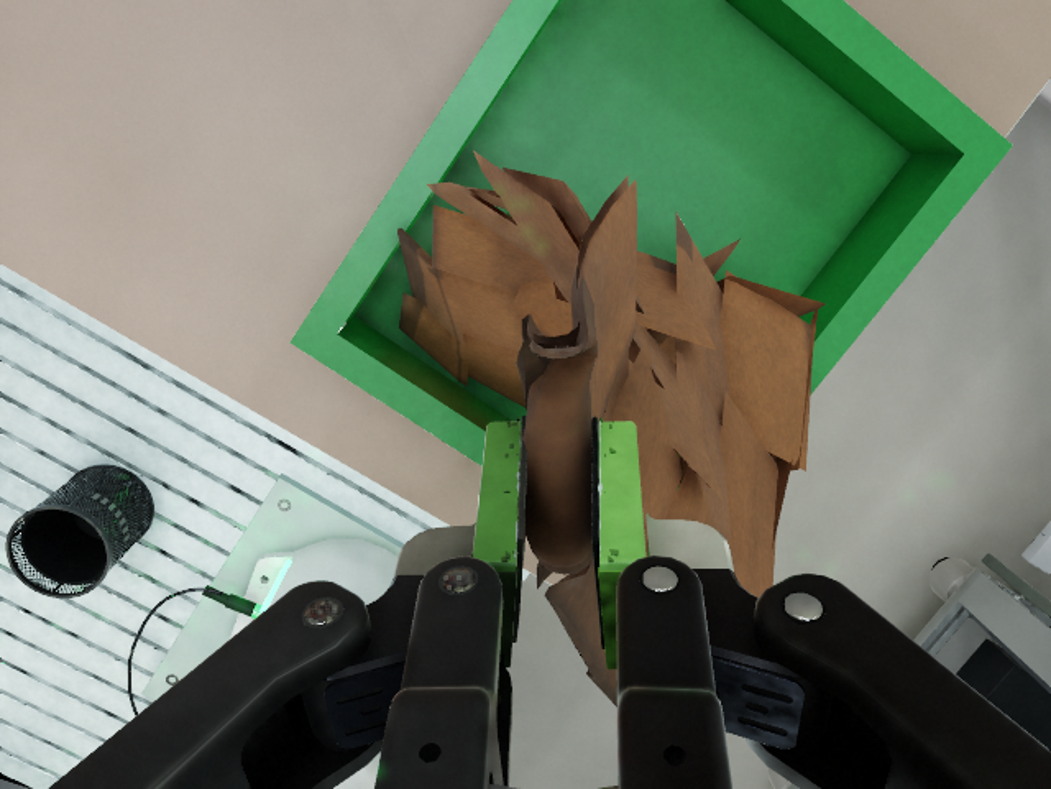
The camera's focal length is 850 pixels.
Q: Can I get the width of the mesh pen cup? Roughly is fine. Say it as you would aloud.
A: eight centimetres
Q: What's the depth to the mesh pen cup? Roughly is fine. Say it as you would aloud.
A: seventy-eight centimetres
